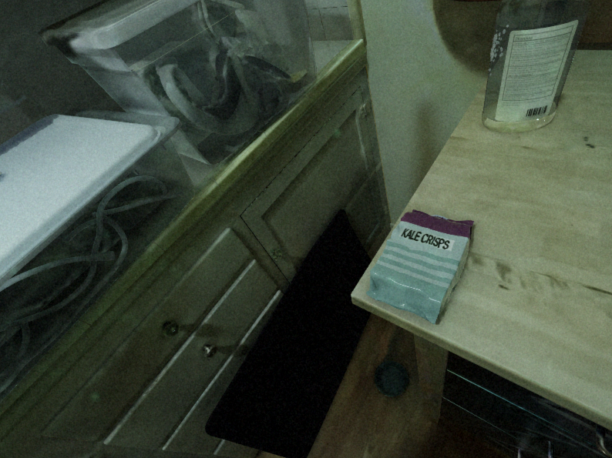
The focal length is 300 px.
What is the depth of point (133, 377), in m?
0.594
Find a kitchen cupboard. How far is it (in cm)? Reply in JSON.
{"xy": [348, 164], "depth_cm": 103.2}
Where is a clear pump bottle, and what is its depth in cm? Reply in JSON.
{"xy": [521, 85], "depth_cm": 41.5}
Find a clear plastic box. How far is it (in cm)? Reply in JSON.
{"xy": [198, 62], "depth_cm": 51.1}
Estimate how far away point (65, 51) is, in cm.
54.8
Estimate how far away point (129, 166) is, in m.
0.444
